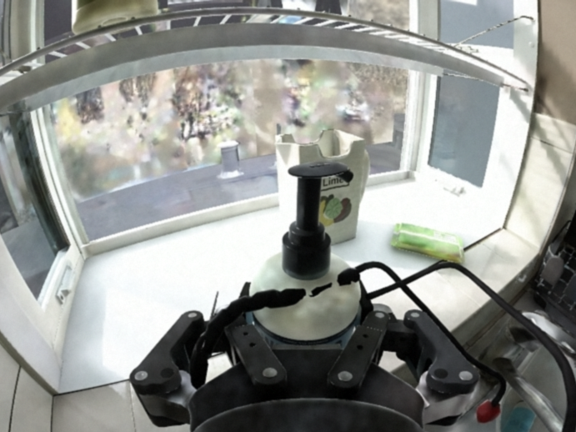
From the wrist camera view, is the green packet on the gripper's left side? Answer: Nope
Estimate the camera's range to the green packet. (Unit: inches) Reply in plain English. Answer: I'd estimate 17.4 inches.
